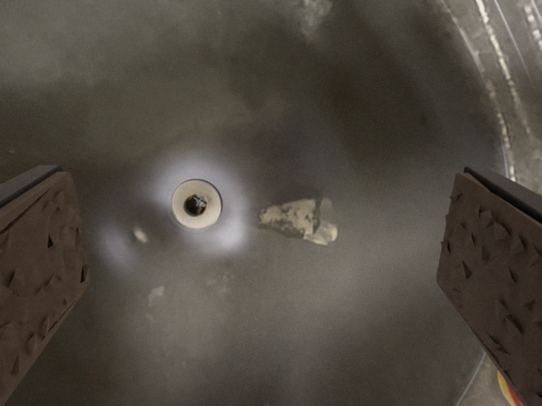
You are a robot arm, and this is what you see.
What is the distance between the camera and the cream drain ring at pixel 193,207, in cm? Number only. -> 48.4
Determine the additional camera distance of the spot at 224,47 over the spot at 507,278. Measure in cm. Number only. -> 31.9
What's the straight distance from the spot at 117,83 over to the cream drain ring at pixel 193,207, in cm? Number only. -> 16.0
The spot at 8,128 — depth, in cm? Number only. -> 37.6
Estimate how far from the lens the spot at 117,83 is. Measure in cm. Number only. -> 39.8
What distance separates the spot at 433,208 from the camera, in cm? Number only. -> 33.8
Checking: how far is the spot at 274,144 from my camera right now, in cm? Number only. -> 43.2
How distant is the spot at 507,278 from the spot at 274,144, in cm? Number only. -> 38.0
